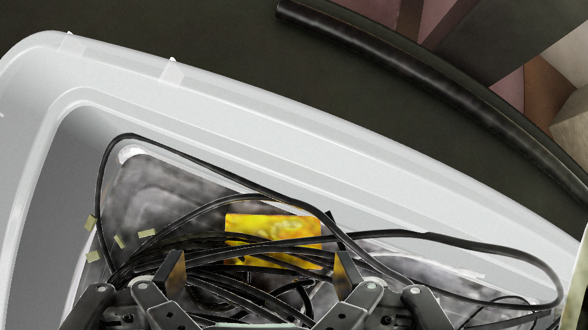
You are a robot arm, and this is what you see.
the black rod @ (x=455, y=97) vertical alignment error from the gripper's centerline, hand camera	up: 10.7 cm
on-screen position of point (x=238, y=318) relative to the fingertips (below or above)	below
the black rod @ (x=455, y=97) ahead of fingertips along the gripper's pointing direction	10.5 cm
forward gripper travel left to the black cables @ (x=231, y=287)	2.5 cm
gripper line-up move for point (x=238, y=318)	left: 1.5 cm, down: 5.8 cm
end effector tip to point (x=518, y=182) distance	32.1 cm
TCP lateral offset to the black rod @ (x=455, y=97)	right: 20.1 cm
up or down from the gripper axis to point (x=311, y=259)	down
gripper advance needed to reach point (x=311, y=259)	4.4 cm
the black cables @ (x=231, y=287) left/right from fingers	left: 2.0 cm
